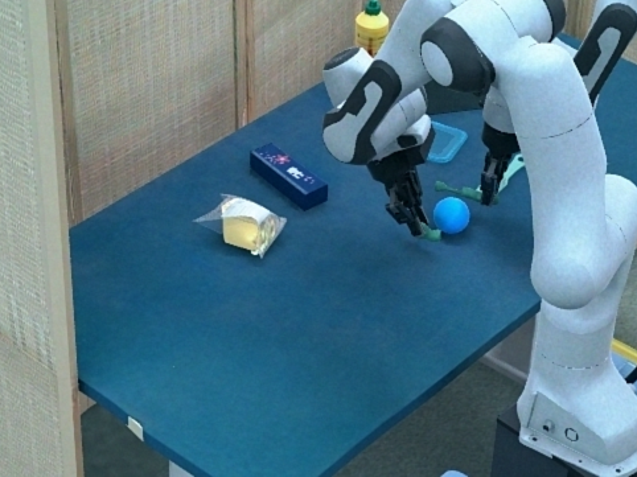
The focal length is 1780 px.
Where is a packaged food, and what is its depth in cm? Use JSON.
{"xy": [250, 217], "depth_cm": 296.1}
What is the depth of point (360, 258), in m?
3.00
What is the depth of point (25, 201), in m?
2.57
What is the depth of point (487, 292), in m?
2.94
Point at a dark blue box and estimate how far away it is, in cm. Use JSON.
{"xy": [272, 168], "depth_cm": 313.8}
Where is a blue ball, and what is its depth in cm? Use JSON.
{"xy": [453, 212], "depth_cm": 303.1}
